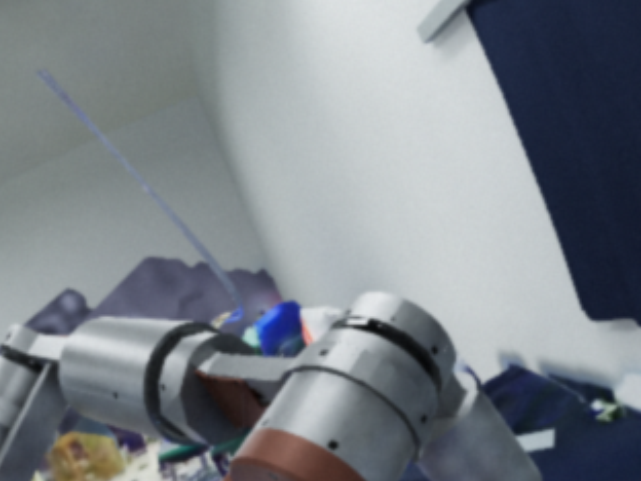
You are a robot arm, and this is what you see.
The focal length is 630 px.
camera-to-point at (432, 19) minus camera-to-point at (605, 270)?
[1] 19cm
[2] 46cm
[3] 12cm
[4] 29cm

[1]

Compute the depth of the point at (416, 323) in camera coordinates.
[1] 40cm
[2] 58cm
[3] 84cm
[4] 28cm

[4]

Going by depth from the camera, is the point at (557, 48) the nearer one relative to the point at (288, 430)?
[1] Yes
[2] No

[2]

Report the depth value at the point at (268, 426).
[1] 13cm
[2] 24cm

[2]

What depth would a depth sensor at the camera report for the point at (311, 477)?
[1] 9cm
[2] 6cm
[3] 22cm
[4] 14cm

[3]

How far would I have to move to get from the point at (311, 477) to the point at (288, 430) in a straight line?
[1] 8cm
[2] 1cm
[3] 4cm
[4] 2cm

[4]

